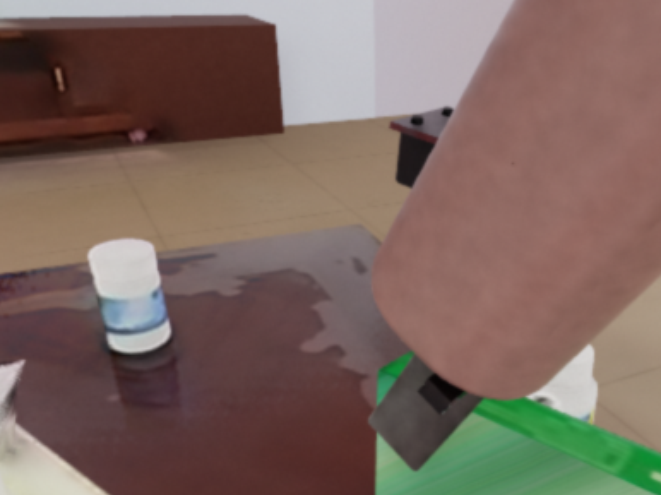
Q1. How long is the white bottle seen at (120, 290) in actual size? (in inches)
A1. 3 inches or so.

